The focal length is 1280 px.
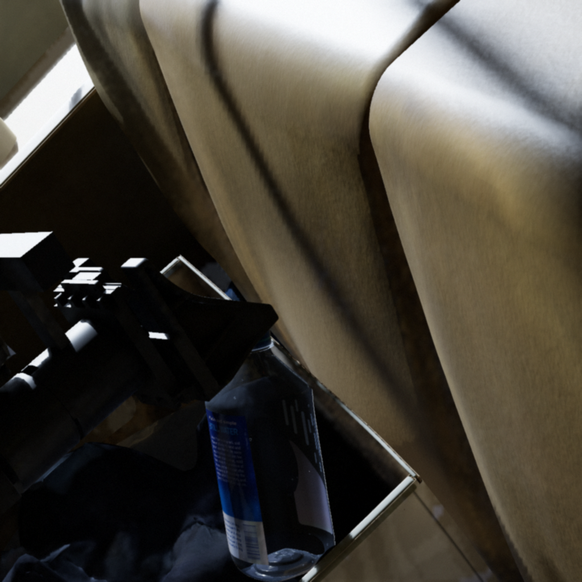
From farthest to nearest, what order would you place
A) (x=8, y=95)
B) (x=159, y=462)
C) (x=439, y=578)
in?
(x=8, y=95) → (x=159, y=462) → (x=439, y=578)

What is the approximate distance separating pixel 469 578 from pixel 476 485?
0.179 feet

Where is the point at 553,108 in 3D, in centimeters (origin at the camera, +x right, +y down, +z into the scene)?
(10.0, -6.9, 48.6)

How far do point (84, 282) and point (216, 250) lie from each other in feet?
1.950

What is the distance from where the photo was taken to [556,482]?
21.22 inches

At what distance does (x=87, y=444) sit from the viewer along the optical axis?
3.207ft

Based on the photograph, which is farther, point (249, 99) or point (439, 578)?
point (249, 99)

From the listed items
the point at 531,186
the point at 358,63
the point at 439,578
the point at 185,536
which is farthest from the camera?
the point at 185,536

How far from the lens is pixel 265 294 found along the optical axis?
1144 mm

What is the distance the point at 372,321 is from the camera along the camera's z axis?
0.774m

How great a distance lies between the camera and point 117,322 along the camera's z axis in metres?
0.781

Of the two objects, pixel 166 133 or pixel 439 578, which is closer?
pixel 439 578

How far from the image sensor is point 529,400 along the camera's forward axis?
534mm

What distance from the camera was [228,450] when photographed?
2.823 ft

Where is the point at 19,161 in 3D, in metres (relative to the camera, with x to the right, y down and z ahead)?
(-0.375, -0.179, 1.771)

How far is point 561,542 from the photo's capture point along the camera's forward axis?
57.4cm

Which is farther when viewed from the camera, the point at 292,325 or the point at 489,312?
the point at 292,325

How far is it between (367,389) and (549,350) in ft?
1.160

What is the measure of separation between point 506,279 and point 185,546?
0.472 metres

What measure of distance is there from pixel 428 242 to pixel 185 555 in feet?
1.280

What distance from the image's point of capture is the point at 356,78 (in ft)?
2.230

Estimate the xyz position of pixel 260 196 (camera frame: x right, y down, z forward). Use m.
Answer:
(-0.022, -0.067, 0.919)

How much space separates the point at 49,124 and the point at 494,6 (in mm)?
1275
